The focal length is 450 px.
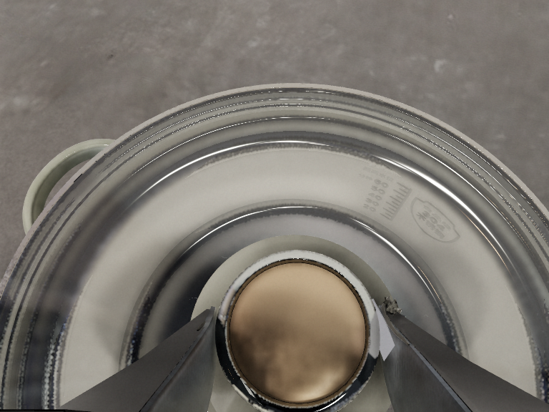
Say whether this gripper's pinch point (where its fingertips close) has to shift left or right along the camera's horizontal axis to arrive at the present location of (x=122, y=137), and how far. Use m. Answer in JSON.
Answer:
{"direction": "left", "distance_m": 0.074}

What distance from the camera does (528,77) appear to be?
1.255ft

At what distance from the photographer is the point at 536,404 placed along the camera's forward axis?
0.08 m

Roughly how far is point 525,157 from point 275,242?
0.29m

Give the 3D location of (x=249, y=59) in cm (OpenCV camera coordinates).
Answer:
(-2.3, -13.1, 39.8)

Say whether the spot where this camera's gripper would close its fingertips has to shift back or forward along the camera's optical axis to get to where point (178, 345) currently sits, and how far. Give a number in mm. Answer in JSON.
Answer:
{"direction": "back", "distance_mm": 30}

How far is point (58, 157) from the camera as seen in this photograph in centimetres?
22.5

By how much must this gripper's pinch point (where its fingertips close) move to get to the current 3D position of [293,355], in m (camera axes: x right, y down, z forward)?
(-0.002, 0.004, -0.018)

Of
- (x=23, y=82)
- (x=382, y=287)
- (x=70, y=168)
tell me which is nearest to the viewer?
(x=382, y=287)

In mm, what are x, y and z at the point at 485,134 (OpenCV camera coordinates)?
(172, -58, 363)

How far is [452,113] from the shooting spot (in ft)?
1.22

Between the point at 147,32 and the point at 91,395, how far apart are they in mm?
393

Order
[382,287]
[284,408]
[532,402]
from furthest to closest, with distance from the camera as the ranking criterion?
1. [382,287]
2. [284,408]
3. [532,402]

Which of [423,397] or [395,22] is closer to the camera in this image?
[423,397]

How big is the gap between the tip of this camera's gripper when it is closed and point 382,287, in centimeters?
3.4

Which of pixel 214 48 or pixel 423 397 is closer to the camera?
pixel 423 397

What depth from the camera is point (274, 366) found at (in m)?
0.11

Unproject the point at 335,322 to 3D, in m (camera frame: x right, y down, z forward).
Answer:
(0.016, 0.031, 0.117)

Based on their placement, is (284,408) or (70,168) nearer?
(284,408)

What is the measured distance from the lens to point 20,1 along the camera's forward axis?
431 millimetres

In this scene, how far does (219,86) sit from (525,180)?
10.31 inches

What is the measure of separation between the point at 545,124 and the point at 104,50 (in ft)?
1.27

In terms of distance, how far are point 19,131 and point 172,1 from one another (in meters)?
0.18

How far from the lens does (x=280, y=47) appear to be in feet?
1.32

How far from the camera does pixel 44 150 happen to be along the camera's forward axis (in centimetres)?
36.9

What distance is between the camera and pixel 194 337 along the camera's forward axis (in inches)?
4.23
